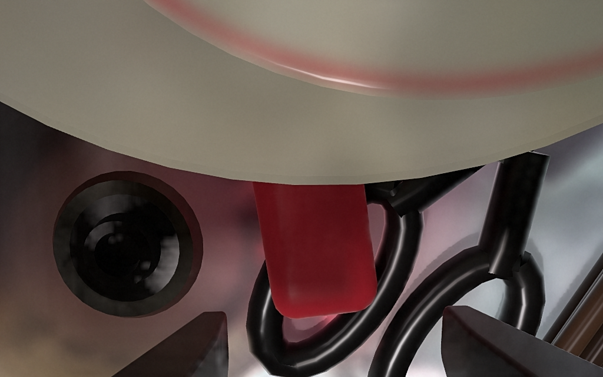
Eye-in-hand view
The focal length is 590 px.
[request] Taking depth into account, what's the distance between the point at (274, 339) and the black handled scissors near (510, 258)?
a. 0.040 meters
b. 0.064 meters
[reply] b.
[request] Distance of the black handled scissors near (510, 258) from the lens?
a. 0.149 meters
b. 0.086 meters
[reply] a.
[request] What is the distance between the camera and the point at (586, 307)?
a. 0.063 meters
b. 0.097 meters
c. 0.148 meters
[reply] c.
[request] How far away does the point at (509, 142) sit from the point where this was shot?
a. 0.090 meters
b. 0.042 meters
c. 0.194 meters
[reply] a.
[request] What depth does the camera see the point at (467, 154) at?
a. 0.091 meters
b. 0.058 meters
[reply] a.
